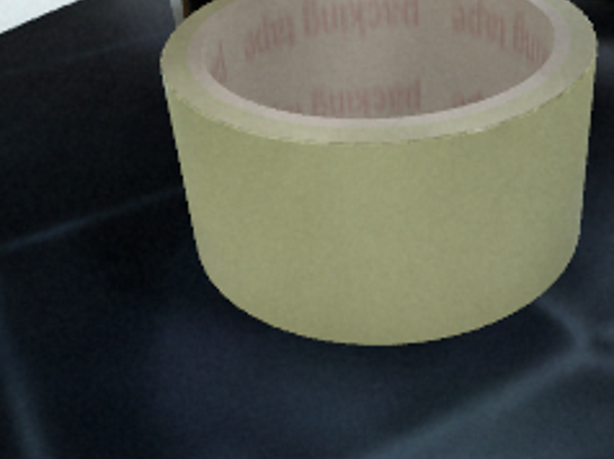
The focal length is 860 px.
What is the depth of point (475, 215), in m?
0.160
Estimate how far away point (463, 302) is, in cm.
17.0
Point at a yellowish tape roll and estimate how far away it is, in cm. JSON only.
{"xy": [403, 83], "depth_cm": 23.6}
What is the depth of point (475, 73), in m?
0.226
